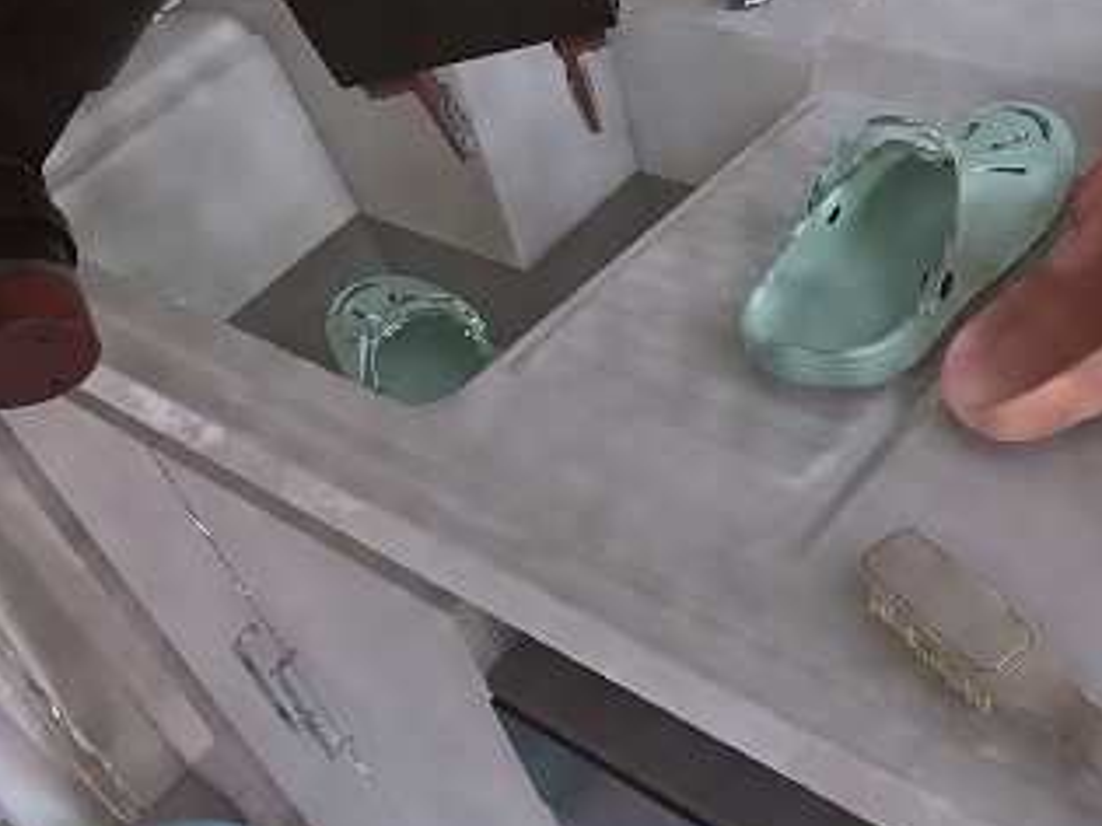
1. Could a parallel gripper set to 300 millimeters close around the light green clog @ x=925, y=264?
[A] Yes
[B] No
[A] Yes
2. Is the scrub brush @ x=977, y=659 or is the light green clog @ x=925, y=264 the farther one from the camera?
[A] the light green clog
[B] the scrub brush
[A] the light green clog
